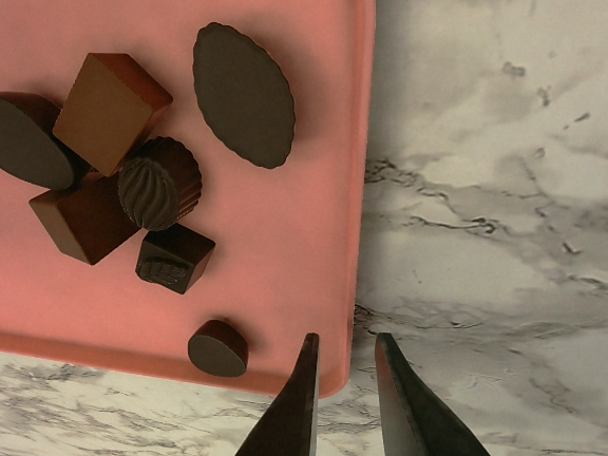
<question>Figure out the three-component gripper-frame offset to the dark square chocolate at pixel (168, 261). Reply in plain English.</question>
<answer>To land the fingertips on the dark square chocolate at pixel (168, 261), translate the gripper 7.4 cm to the left, 4.3 cm up and 0.8 cm forward.</answer>
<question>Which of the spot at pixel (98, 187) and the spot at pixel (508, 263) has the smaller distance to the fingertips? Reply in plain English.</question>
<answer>Of the spot at pixel (98, 187) and the spot at pixel (508, 263), the one the claw is nearest to is the spot at pixel (508, 263).</answer>
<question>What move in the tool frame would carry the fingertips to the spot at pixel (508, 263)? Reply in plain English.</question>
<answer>Using the gripper's own axes, the move from the fingertips to the spot at pixel (508, 263) is 6.5 cm to the right, 4.3 cm up and 0.6 cm forward.</answer>
